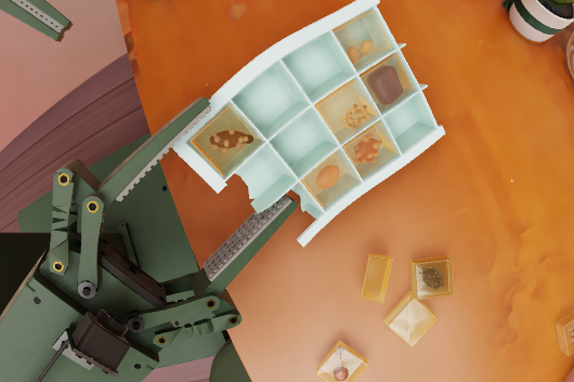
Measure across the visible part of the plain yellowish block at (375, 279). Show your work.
Actual span ≈ 3.2 cm
Opposite edges: (371, 300), (381, 255)
Span in the image = √((381 - 371)² + (300 - 255)²) = 46 px
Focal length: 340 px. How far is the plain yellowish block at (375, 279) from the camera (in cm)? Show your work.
Depth = focal length × actual span / span in the image = 340 × 3.2 / 46 = 23.7 cm
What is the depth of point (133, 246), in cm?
73.0
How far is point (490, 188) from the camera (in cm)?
23.5
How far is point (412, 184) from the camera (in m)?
0.245
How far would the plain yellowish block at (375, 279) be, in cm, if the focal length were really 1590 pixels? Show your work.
Depth = focal length × actual span / span in the image = 1590 × 3.2 / 46 = 110.6 cm
